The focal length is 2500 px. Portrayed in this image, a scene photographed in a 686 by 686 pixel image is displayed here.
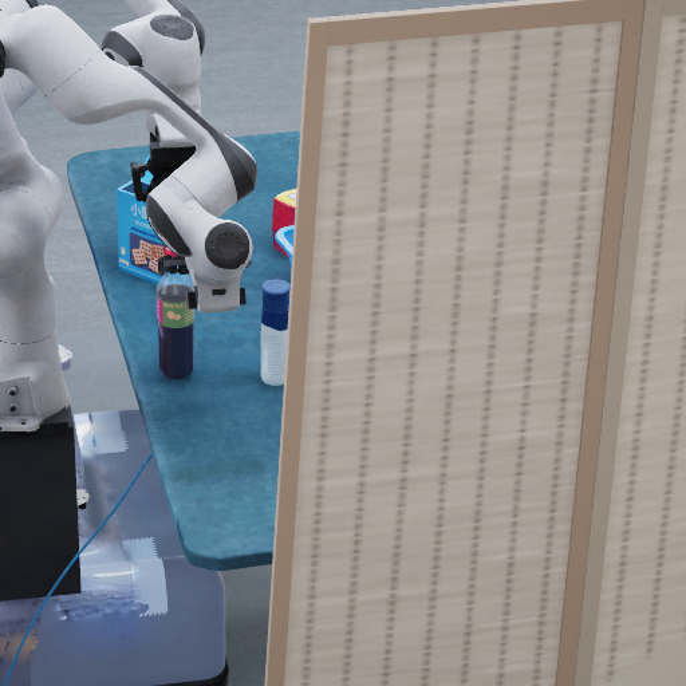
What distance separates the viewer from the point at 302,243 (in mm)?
3194

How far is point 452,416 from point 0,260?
0.822m

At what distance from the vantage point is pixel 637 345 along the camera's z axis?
3.410 metres

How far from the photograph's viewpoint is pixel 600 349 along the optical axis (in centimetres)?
338.7

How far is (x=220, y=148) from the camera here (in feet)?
12.275

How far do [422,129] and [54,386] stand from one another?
3.600 feet

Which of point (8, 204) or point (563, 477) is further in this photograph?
point (8, 204)

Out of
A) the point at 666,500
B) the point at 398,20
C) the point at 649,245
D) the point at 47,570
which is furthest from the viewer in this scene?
the point at 47,570

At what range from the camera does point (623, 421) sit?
11.376 feet

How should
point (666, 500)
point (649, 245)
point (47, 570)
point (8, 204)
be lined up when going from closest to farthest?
1. point (649, 245)
2. point (666, 500)
3. point (8, 204)
4. point (47, 570)

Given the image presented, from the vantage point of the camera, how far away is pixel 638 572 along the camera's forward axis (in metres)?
3.613

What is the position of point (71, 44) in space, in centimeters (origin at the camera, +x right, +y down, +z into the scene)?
(-39.8, -43.7, 366.2)

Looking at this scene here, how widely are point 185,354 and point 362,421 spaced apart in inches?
33.06

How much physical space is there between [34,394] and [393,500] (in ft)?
2.649

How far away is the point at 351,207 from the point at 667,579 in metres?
0.826

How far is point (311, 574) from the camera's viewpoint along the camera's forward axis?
3.470 meters

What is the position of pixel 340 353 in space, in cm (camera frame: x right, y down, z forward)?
(-0.3, 1.3, 329.7)

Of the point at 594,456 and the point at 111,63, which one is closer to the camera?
the point at 594,456

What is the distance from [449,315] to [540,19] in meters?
0.427

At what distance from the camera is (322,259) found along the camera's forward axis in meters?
3.219

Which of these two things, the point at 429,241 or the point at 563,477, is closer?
the point at 429,241

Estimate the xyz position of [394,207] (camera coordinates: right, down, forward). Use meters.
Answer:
(0.066, -0.174, 3.205)

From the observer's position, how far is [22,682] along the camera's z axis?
429.1 centimetres
